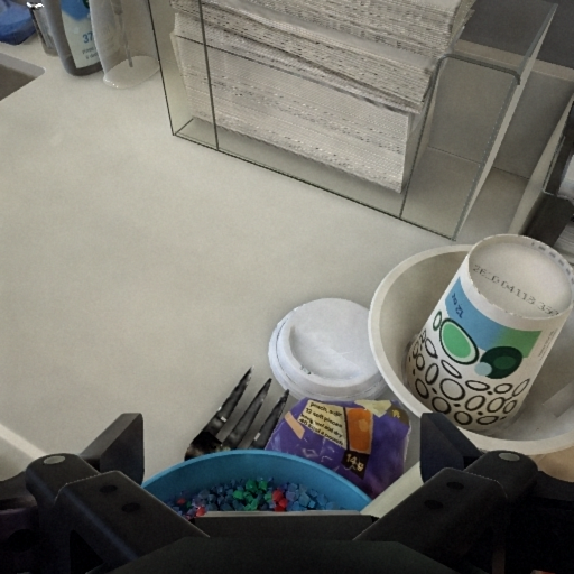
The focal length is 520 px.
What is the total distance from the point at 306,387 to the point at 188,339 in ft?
0.320

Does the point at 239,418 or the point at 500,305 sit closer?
the point at 500,305

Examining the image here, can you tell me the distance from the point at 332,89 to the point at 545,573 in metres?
0.369

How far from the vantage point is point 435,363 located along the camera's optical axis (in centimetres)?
32.4

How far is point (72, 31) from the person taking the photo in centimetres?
56.3

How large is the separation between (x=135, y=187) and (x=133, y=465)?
38.3 cm

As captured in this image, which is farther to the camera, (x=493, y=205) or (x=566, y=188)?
(x=493, y=205)

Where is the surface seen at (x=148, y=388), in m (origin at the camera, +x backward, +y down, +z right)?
(-0.361, 0.071, -0.097)

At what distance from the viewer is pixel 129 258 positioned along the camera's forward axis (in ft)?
1.426

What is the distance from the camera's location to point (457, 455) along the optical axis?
126 mm

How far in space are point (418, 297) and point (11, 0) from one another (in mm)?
685

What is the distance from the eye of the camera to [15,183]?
49.0 cm

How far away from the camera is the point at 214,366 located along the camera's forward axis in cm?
37.3

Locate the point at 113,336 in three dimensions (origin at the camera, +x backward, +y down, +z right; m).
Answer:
(-0.387, 0.037, -0.130)

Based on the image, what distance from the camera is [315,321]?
1.239ft

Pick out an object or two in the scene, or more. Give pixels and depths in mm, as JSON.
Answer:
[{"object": "clear holder", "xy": [436, 174], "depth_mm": 412}]

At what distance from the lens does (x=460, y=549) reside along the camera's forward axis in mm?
79

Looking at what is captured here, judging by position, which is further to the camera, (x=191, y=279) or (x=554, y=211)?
(x=191, y=279)
